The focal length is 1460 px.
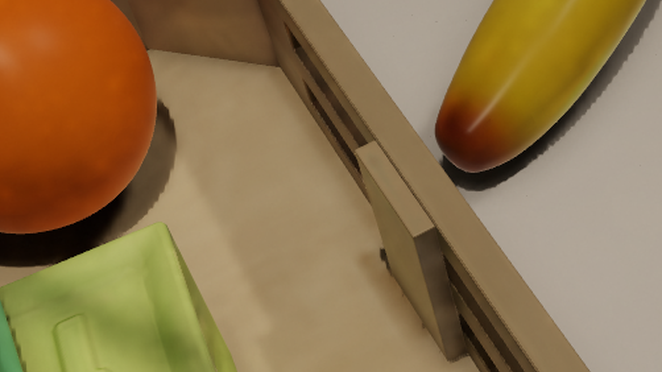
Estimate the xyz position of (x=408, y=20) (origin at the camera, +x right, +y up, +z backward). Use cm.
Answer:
(2.2, 4.8, -42.7)

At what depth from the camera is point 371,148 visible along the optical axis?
326 mm

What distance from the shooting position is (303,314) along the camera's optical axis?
36.1 cm

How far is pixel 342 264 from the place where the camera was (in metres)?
0.368

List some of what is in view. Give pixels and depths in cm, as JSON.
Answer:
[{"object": "orange fruit", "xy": [48, 58], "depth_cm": 35.2}]

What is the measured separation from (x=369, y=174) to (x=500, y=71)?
6.2 centimetres

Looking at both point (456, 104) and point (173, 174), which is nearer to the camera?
point (456, 104)

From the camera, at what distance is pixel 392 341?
1.148ft

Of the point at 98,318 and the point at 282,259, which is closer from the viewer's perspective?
the point at 98,318

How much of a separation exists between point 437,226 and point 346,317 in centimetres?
5.9

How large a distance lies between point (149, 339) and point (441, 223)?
6.6cm

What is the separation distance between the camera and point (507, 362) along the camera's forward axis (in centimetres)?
30.4

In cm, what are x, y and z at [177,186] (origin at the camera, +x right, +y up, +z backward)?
(-4.2, 0.0, -39.8)

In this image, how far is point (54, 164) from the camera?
35.6 centimetres

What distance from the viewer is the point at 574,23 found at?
0.371m

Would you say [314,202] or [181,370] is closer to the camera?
[181,370]

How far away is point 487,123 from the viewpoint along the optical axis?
1.194ft

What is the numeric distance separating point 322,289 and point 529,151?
0.068m
